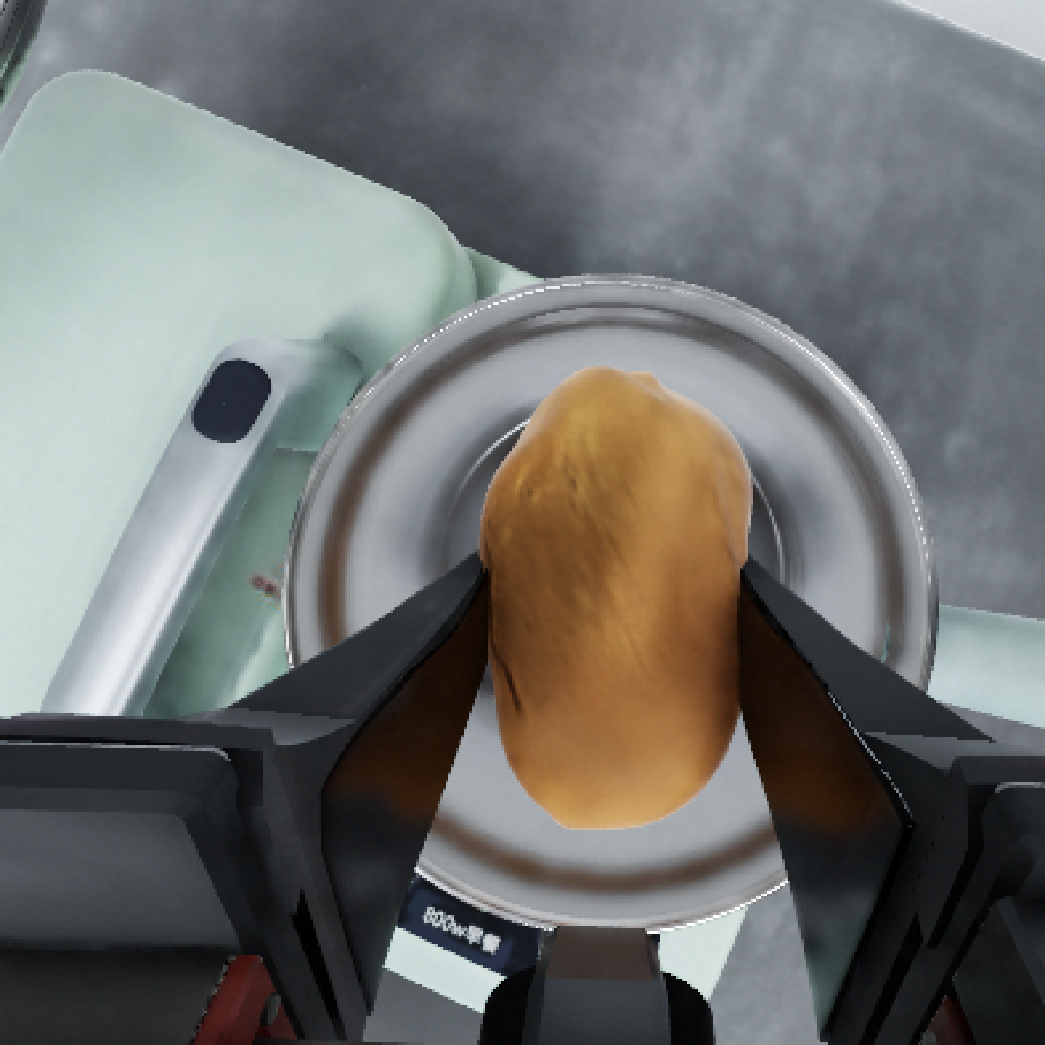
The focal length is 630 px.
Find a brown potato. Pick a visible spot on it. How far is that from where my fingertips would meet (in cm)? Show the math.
Where the fingertips would meet: pixel (616, 570), depth ≈ 12.9 cm
Brown potato: pixel (635, 537), depth ≈ 11.0 cm
Forward = object depth - fingertip depth = 11.0 - 12.9 = -1.9 cm
Right of the fingertips ≈ 0.3 cm
Down from the fingertips ≈ -0.8 cm
Total distance = √(forward² + right² + down²) = √((-1.9)² + 0.3² + (-0.8)²) = 2.1 cm
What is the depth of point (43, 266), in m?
0.210
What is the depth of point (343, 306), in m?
0.208
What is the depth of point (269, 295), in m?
0.208
